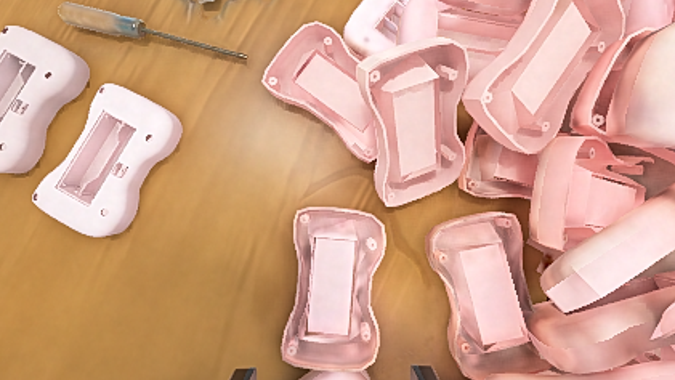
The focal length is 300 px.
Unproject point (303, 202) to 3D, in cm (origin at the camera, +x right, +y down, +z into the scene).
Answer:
(-2.1, 0.5, 18.9)

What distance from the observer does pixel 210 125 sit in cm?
18.9

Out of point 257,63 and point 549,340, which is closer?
point 549,340

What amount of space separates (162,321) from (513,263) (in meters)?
0.208

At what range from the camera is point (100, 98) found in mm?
171

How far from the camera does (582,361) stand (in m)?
0.138

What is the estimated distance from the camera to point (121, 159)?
171 mm

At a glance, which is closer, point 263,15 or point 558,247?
point 558,247

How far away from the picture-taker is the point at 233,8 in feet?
0.615

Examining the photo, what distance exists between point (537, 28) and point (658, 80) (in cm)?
4.8

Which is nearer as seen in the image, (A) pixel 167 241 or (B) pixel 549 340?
(B) pixel 549 340

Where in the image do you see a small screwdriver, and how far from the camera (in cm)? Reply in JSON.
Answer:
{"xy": [80, 18], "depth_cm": 17.4}

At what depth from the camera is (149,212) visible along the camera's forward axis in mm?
189

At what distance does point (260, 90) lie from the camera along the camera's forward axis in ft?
0.618

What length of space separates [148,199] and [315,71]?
131mm

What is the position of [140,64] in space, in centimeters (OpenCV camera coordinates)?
(-12.9, -8.4, 18.8)

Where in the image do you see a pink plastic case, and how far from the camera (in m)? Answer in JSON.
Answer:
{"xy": [103, 209], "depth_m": 0.173}

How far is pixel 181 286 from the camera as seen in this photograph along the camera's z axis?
7.49 inches

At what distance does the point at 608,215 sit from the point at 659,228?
3.8 cm
